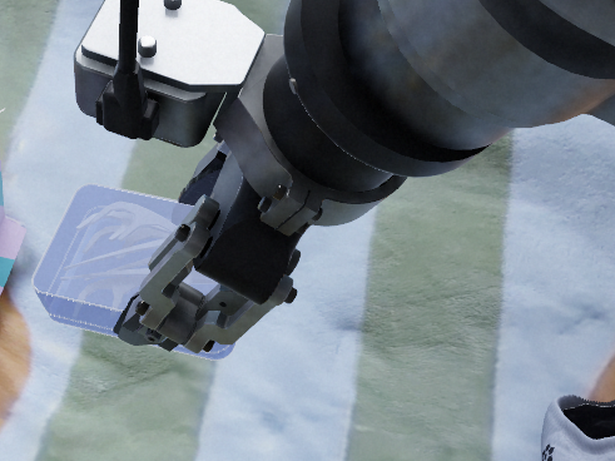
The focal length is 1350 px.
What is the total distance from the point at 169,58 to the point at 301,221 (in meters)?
0.061

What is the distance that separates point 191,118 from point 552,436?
0.311 metres

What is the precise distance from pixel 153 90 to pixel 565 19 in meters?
0.128

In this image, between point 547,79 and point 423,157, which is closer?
point 547,79

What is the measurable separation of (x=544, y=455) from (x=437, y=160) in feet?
1.026

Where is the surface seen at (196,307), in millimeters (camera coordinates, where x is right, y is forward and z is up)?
(-38, 461, -26)

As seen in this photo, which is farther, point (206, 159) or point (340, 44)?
point (206, 159)

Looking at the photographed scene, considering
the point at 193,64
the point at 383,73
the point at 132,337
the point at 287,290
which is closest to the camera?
the point at 383,73

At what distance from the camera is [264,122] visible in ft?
1.301

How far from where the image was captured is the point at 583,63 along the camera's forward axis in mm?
319

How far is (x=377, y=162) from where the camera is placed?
0.362 m

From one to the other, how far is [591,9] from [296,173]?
0.130 m

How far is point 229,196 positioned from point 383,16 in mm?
108

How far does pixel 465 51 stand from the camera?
32.1cm

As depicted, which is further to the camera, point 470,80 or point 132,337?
point 132,337

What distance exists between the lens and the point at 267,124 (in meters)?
0.396

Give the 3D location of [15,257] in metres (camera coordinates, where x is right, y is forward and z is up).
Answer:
(-0.153, 0.712, -0.014)

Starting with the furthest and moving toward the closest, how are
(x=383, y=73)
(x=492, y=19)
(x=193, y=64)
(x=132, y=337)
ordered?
1. (x=132, y=337)
2. (x=193, y=64)
3. (x=383, y=73)
4. (x=492, y=19)

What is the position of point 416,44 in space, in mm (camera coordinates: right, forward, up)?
(26, 329, 45)

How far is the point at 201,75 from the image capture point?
1.294 ft

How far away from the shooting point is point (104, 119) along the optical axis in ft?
1.296

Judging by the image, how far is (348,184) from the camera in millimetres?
396

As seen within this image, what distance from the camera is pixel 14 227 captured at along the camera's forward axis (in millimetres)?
721
